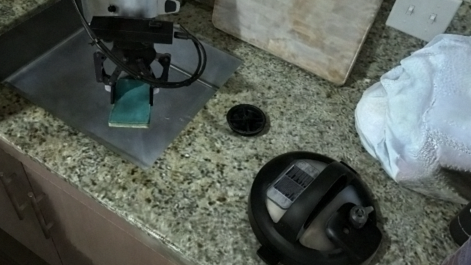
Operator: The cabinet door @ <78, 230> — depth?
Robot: 0.991 m.
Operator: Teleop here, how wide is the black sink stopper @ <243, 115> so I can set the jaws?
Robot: 0.081 m.
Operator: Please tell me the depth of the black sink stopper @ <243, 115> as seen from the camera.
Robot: 0.919 m.
